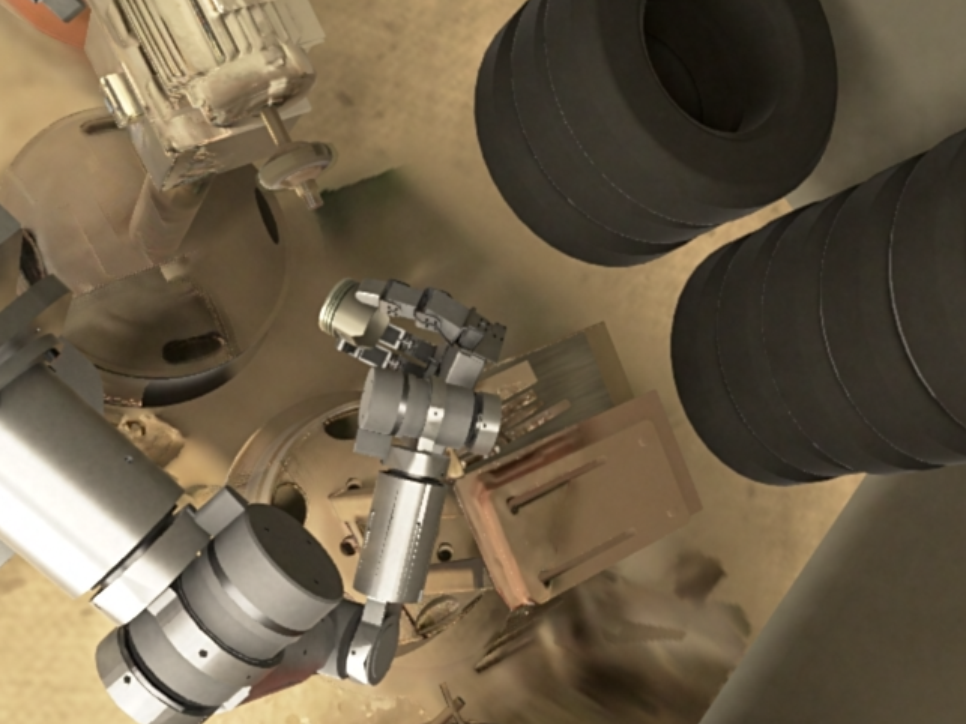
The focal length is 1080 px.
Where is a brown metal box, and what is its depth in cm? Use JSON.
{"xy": [631, 475], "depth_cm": 166.8}
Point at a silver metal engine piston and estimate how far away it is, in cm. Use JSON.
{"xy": [344, 316], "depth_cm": 120.1}
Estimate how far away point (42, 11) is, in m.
2.273
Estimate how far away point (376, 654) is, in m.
1.000
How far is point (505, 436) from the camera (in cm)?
165.7
